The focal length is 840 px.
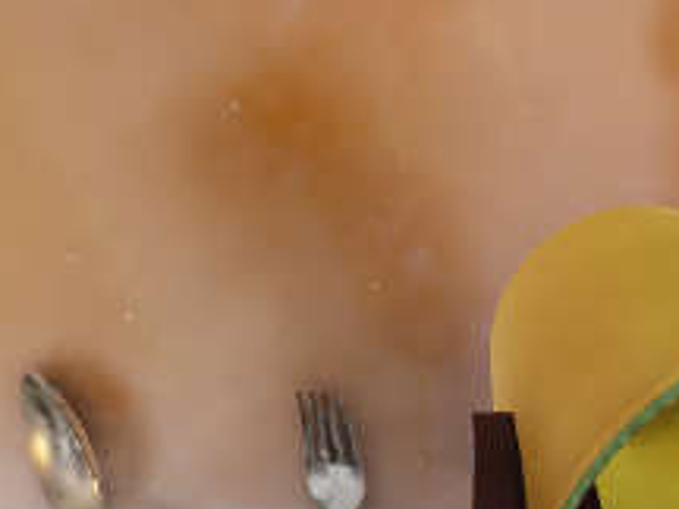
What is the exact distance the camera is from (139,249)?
0.945 ft

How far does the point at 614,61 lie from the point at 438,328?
109 mm

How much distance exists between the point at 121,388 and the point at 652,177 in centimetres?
19.7

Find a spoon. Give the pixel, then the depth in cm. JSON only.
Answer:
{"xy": [58, 425], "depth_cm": 30.3}

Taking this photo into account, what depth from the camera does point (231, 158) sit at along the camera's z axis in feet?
0.916

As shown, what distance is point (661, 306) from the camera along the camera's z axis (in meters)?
0.099

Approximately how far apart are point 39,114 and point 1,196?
0.096 ft

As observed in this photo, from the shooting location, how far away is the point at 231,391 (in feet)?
0.997

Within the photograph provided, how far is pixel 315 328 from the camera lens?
29.7cm

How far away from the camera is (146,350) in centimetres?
29.9

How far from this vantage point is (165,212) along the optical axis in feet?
0.933

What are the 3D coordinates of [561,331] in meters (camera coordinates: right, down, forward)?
(0.032, 0.011, 0.116)

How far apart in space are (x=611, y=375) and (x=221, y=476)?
241 millimetres

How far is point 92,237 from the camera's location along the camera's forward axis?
287mm

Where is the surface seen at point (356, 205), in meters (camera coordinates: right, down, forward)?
(0.007, -0.016, 0.284)

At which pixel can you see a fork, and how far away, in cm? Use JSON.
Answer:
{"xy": [341, 491], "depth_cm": 30.5}
